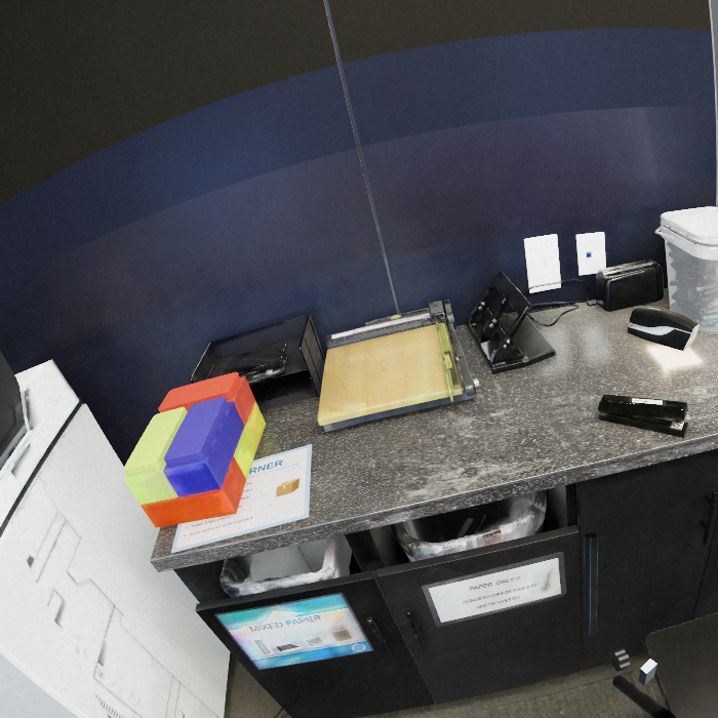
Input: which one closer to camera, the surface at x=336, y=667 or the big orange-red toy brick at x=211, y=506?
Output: the big orange-red toy brick at x=211, y=506
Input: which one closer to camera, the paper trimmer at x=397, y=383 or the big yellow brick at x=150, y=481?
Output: the big yellow brick
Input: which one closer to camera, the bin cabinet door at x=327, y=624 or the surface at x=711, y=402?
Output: the surface at x=711, y=402
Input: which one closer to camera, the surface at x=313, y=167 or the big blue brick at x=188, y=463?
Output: the big blue brick at x=188, y=463
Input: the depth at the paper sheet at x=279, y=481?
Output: 105.1 cm
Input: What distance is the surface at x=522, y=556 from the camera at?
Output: 97.5 cm
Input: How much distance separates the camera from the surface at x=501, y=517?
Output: 143.2 cm
